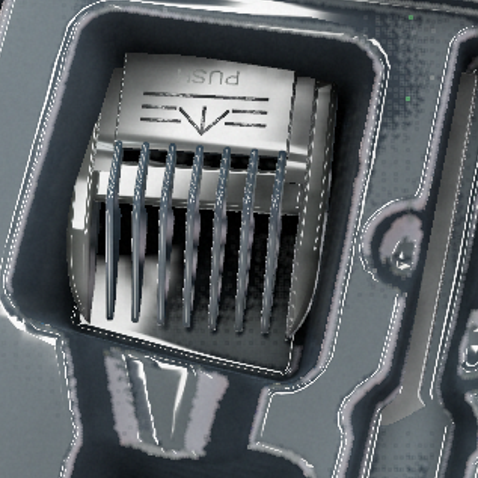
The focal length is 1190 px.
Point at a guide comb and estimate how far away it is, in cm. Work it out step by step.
Position in the image: (184, 89)
Edges: (188, 327), (211, 59)
Size in the image = √((211 - 188)² + (327 - 59)²) = 269 px
Physical size ≈ 5.1 cm
Depth = focal length · physical size / size in the image = 1190 · 5.1 / 269 = 22.6 cm
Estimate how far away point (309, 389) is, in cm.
19.5
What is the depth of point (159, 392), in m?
0.213
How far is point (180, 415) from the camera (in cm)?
21.1
